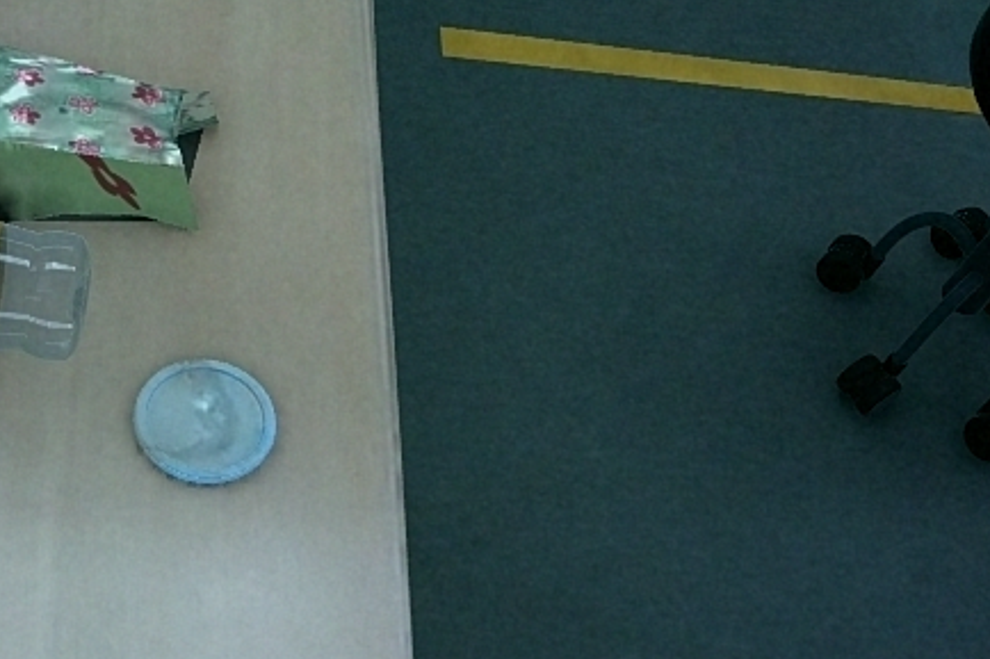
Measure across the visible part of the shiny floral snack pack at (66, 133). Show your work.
Physical size ~ 8.7 cm
Endpoints: (50, 220), (80, 66)
Apparent size = sqrt((80 - 50)**2 + (220 - 66)**2) = 157 px
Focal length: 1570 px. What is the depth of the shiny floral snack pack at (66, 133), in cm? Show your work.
Distance = focal length * physical size / apparent size = 1570 * 8.7 / 157 = 87.0 cm
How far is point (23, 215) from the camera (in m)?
0.842
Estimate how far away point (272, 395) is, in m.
0.810
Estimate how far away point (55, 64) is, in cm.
85.7
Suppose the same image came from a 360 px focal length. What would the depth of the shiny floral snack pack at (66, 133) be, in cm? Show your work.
Distance = focal length * physical size / apparent size = 360 * 8.7 / 157 = 19.9 cm
